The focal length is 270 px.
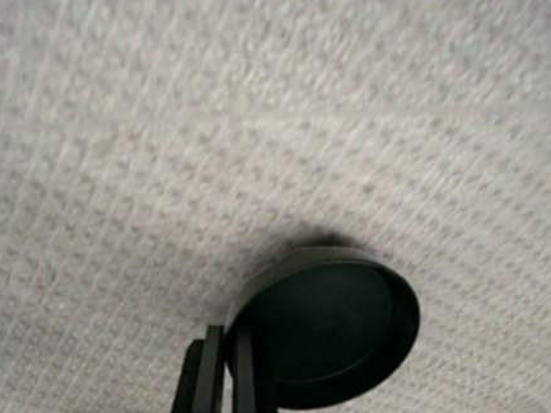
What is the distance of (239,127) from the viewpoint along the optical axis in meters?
0.106

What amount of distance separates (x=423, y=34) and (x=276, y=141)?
62 mm

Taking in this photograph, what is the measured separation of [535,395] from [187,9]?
309mm

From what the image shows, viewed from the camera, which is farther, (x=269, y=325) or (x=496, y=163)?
(x=496, y=163)

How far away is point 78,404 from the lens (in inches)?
5.10

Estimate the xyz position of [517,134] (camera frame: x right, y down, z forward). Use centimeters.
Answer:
(10.0, -2.9, 13.3)

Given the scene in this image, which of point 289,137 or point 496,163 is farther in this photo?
point 496,163

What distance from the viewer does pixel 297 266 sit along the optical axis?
95 mm

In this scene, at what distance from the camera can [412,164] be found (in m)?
0.127

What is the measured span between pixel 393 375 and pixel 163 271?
15.8 centimetres

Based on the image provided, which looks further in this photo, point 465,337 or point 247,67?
point 465,337

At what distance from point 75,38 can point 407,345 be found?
0.172 metres

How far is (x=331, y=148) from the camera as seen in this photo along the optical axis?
0.381ft

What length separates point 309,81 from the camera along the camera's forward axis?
0.350ft

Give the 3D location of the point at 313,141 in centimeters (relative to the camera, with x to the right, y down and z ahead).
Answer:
(1.4, -2.5, 11.4)

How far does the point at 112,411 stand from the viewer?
136 mm

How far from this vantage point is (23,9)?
0.080m

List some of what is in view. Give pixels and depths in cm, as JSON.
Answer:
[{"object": "black container", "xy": [350, 295], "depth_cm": 11.8}]
